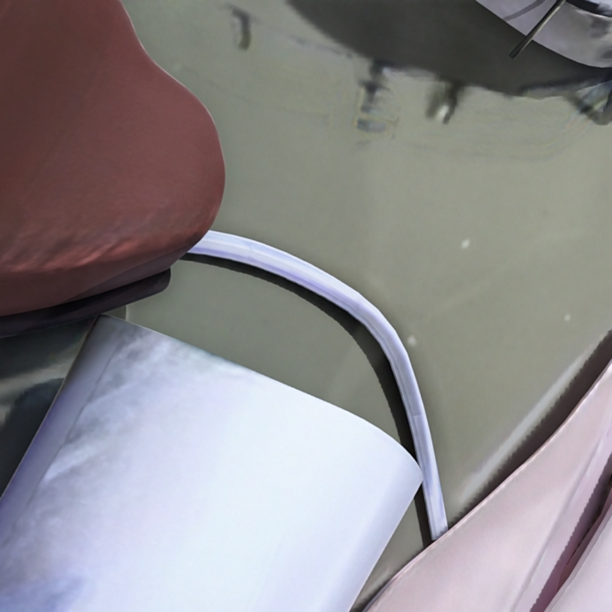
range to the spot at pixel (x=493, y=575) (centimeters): 30
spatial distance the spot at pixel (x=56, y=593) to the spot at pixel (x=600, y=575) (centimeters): 14
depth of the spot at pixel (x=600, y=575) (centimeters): 30
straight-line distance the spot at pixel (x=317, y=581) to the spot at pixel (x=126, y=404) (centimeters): 5
